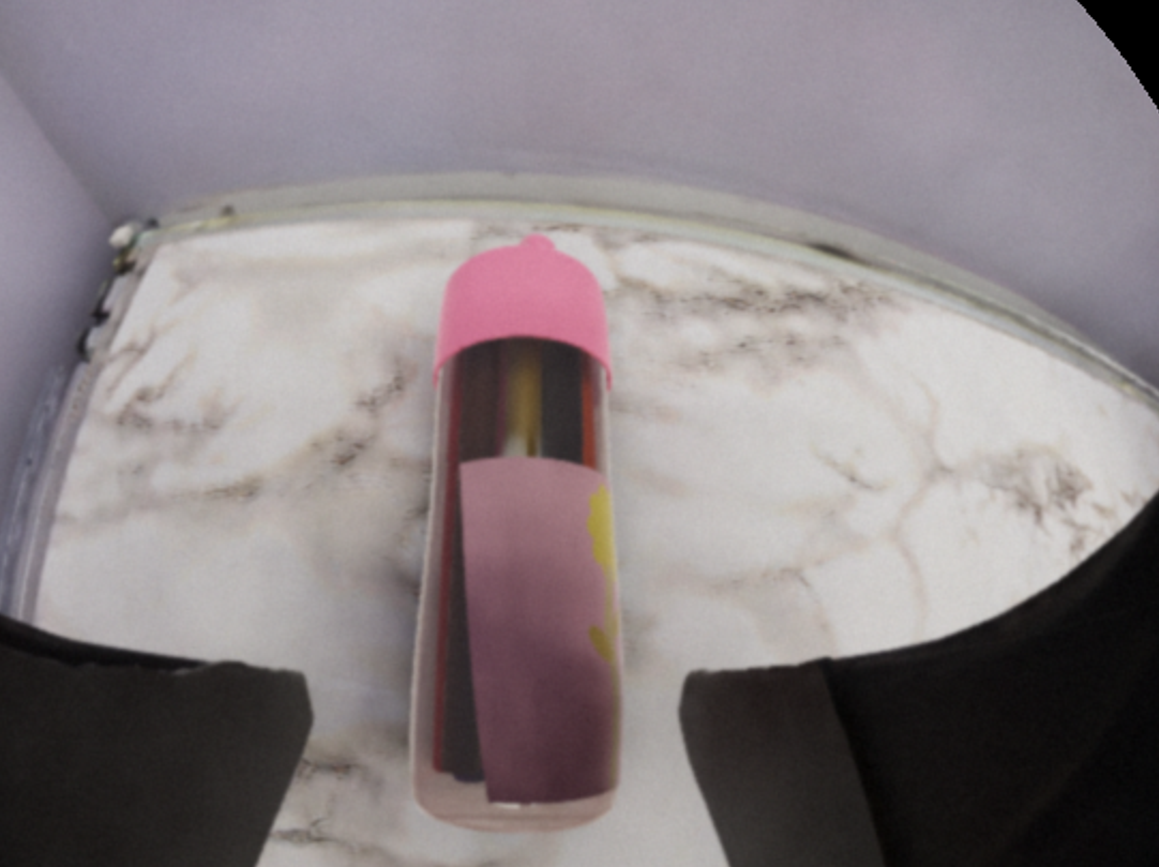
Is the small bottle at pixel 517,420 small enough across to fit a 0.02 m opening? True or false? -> false
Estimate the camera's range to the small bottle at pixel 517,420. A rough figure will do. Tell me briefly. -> It's roughly 0.10 m from the lens.
